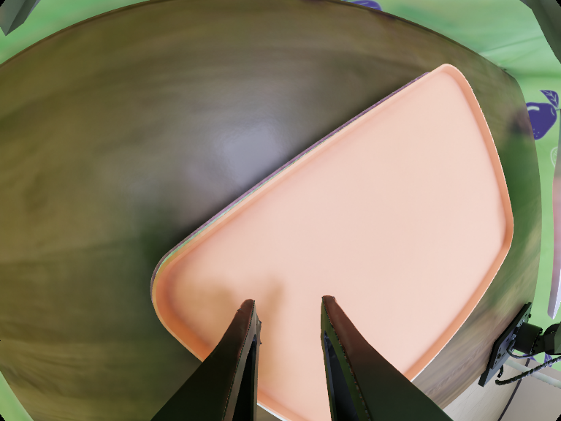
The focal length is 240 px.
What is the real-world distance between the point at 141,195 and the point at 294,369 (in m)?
0.16

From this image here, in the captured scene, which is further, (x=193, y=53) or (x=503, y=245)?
(x=503, y=245)

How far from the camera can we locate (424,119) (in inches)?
6.06

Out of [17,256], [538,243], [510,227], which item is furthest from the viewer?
[538,243]

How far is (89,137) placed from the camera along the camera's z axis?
129 mm

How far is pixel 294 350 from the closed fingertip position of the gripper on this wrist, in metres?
0.07

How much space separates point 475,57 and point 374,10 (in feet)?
0.76

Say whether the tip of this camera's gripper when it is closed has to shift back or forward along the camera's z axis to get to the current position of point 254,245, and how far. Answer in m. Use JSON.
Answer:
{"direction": "forward", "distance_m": 0.035}

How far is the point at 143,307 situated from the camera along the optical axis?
0.14 metres

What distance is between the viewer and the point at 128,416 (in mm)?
132

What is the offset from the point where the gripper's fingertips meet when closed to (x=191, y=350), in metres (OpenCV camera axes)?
(-0.054, 0.039, 0.018)

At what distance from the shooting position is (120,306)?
0.450ft

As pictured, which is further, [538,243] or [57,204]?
[538,243]

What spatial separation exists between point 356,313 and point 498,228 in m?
0.21

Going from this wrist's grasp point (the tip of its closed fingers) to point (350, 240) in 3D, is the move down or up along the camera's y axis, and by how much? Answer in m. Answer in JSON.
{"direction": "up", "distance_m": 0.022}

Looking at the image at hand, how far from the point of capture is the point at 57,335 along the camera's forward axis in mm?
119

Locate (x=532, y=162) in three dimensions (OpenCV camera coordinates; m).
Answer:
(0.563, -0.107, 0.309)

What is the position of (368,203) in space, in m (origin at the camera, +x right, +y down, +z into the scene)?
(0.056, -0.004, 0.145)

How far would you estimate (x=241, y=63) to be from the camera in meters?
0.16

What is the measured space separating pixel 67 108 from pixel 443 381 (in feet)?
1.78

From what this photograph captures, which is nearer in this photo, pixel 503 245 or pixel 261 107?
pixel 261 107

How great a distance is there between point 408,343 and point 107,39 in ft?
1.21

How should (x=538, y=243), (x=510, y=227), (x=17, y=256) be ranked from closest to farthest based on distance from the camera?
(x=17, y=256) < (x=510, y=227) < (x=538, y=243)

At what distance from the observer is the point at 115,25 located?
0.13m

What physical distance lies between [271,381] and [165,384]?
0.301 feet

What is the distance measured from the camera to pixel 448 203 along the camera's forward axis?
16.5 cm

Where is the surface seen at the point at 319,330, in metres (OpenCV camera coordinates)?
(0.026, 0.079, 0.144)
